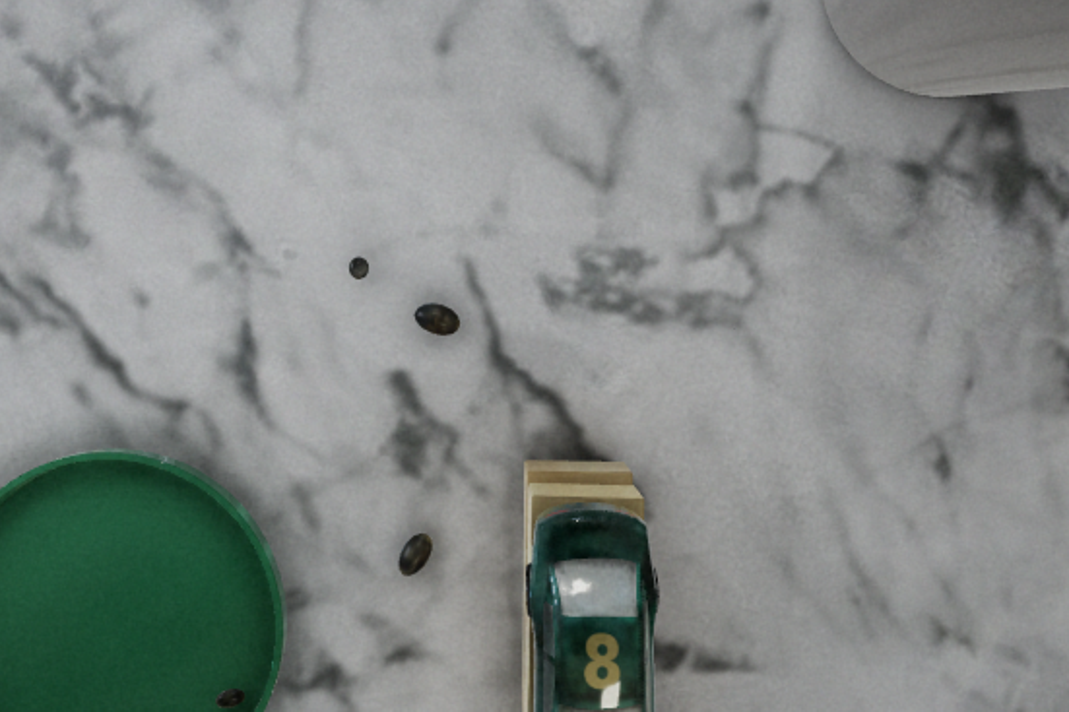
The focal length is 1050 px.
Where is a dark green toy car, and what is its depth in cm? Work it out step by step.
Location: (579, 615)
Endpoints: (525, 607), (657, 607)
Apparent size = 657 - 525 = 132 px
Physical size ≈ 2.7 cm
Distance = focal length * physical size / apparent size = 1050 * 2.7 / 132 = 21.5 cm
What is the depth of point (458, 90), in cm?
26.7
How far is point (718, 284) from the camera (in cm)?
26.4
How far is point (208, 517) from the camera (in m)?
0.263
